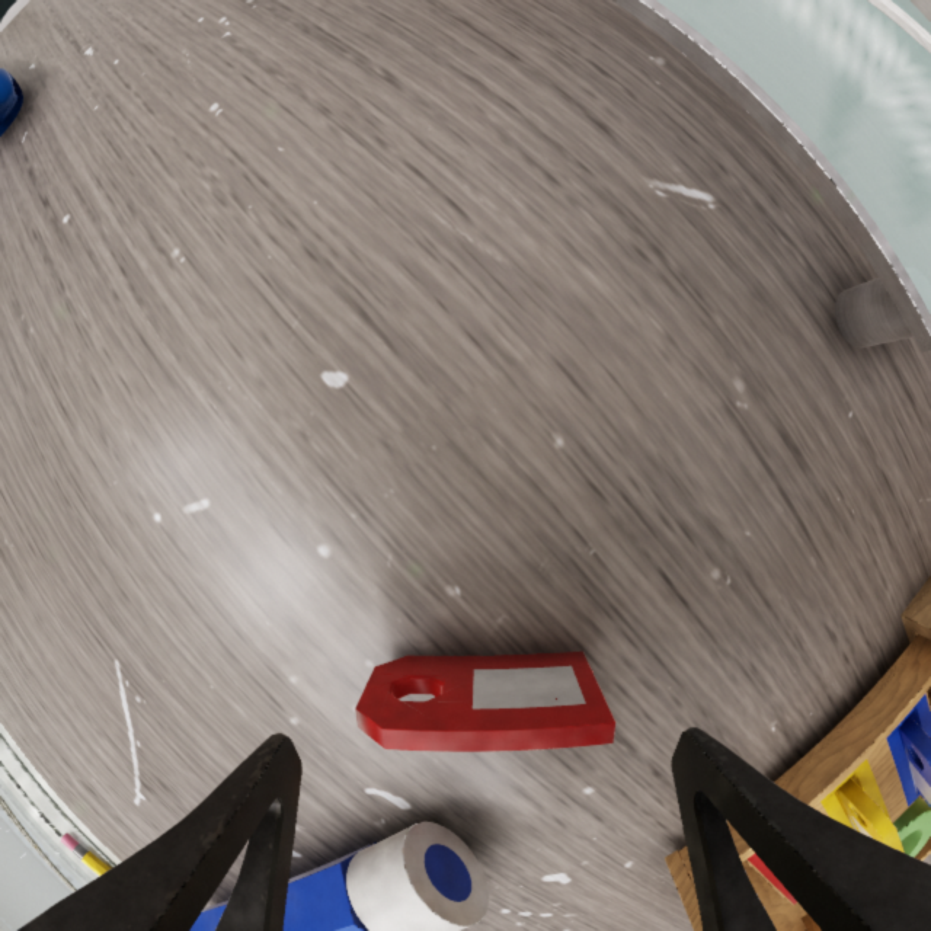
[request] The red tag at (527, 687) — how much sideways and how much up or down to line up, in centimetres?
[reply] Right 0.8 centimeters, up 0.0 centimeters.
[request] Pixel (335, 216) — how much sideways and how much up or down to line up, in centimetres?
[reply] Left 4.6 centimeters, up 11.4 centimeters.
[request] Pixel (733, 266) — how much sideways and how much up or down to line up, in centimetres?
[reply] Right 7.2 centimeters, up 10.3 centimeters.
